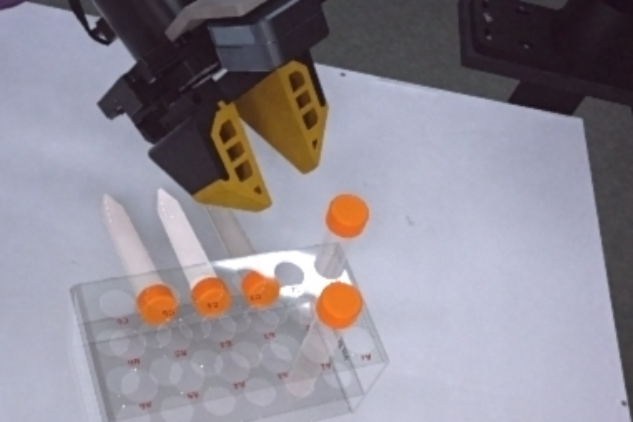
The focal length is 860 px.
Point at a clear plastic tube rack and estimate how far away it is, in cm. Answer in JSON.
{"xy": [218, 366], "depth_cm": 51.1}
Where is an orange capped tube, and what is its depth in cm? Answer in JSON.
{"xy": [117, 231], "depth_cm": 51.9}
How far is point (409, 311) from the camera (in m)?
0.569
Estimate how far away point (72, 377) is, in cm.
49.2
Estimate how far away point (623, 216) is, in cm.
162.1
